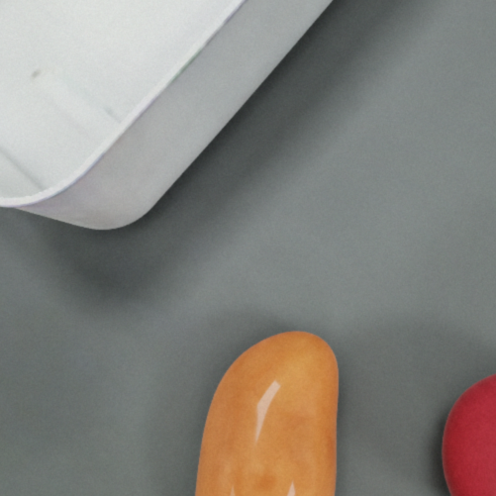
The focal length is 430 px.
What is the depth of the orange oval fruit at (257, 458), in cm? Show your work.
True span ≈ 6.2 cm
Edge pixels: (200, 457), (336, 460)
Apparent span = √((336 − 200)² + (460 − 457)²) = 136 px
Distance = focal length × true span ÷ apparent span = 430 × 6.2 ÷ 136 = 19.6 cm
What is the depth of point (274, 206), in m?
0.24
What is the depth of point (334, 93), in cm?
24.3
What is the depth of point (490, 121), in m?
0.23
